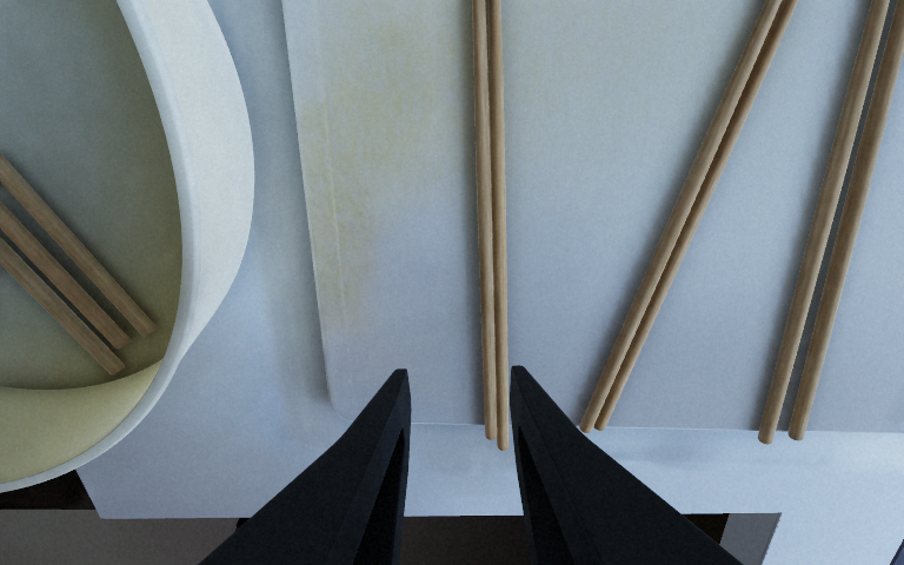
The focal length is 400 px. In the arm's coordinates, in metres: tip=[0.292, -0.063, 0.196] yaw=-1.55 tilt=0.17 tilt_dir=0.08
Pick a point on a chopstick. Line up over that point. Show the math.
Chopstick: at (829, 293)
Where the gripper would land: (459, 266)
Offset right in the image ≈ 0.181 m
Offset up in the image ≈ -0.019 m
Image right, in the arm's axes = (cos(yaw), sin(yaw)) = (cos(-1.55), sin(-1.55)) = (0.021, -1.000)
Image up, in the arm's axes = (-sin(yaw), cos(yaw)) = (1.000, 0.021)
Move = offset right × image right + offset up × image up = 0.181 × (0.021, -1.000) + (-0.019) × (1.000, 0.021) = (-0.015, -0.181) m
Target = tip + move = (0.292, -0.063) + (-0.015, -0.181) = (0.277, -0.244) m
Length of the move = √((-0.015)² + (-0.181)²) = 0.182 m
Lined up before moving (within 0.02 m)? 0.182 ≥ 0.02, so no
